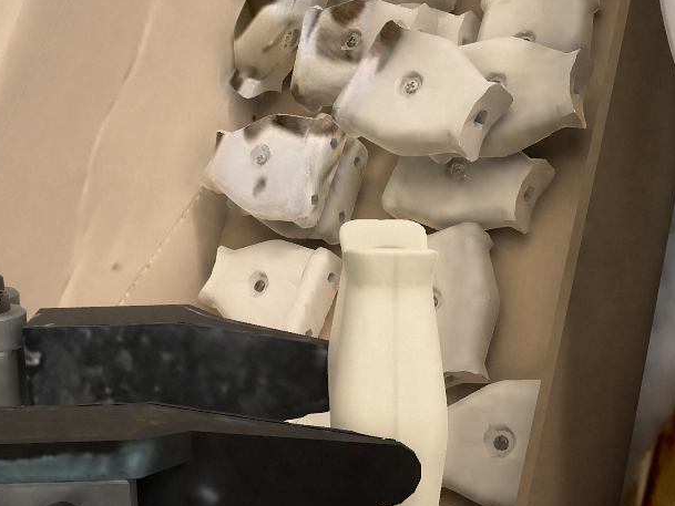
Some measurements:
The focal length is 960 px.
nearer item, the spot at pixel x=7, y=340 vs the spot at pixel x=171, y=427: The spot at pixel x=171, y=427
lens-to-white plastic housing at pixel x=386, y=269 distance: 4.9 inches
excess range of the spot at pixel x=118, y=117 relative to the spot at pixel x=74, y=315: 5.9 inches
